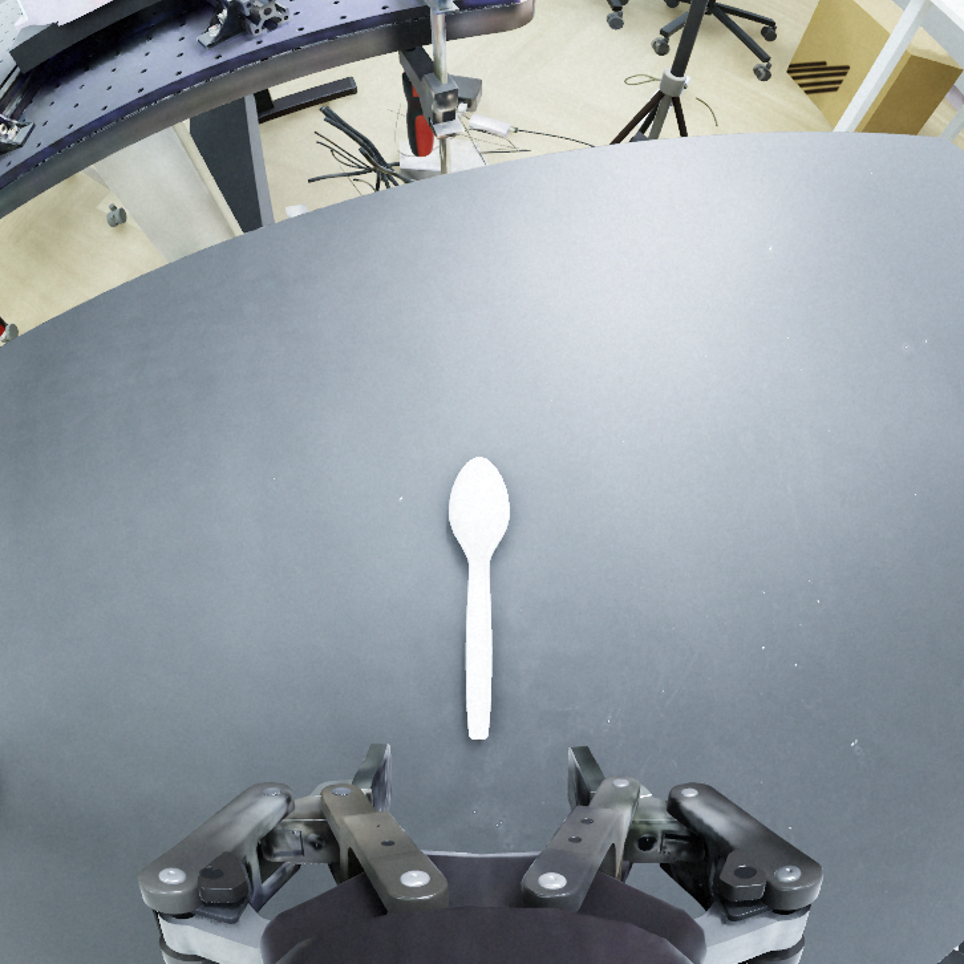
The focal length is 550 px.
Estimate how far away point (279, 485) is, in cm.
29.0
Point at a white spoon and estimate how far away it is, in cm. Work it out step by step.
Location: (481, 491)
Endpoints: (479, 456), (479, 737)
Apparent size = 737 - 456 = 281 px
True size ≈ 14.4 cm
Depth = focal length · true size / apparent size = 550 · 14.4 / 281 = 28.2 cm
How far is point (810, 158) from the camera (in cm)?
37.2
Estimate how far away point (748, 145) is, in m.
0.37
